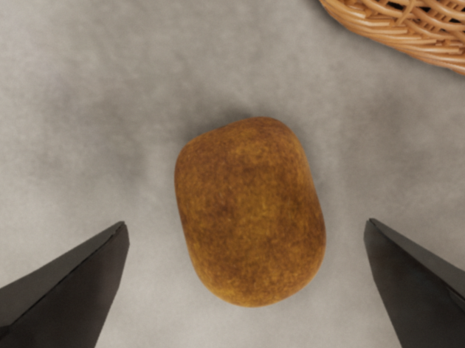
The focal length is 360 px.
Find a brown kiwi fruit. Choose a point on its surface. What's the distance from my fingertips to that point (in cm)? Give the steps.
Where the fingertips would meet: at (248, 236), depth ≈ 13.1 cm
Brown kiwi fruit: at (238, 201), depth ≈ 11.8 cm
Forward = object depth - fingertip depth = 11.8 - 13.1 = -1.3 cm
Right of the fingertips ≈ -0.3 cm
Down from the fingertips ≈ -1.4 cm
Straight-line distance = √(forward² + right² + down²) = √((-1.3)² + (-0.3)² + (-1.4)²) = 1.9 cm
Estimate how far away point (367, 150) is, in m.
0.165
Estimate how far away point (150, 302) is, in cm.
17.0
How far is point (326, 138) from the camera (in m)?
0.163
